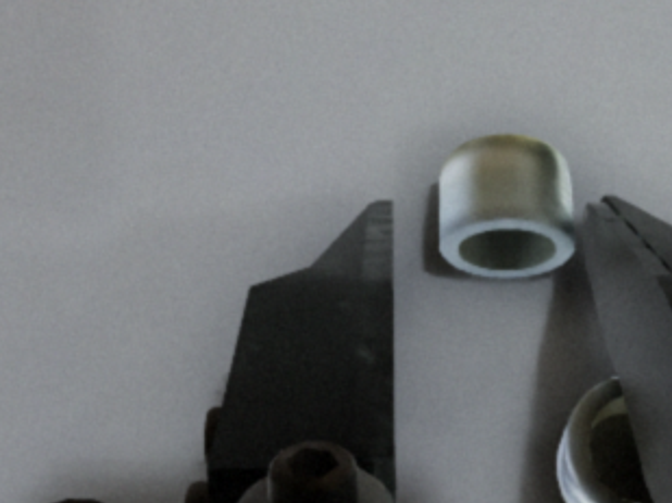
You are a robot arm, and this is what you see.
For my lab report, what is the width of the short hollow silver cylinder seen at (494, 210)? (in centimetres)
1.4 cm
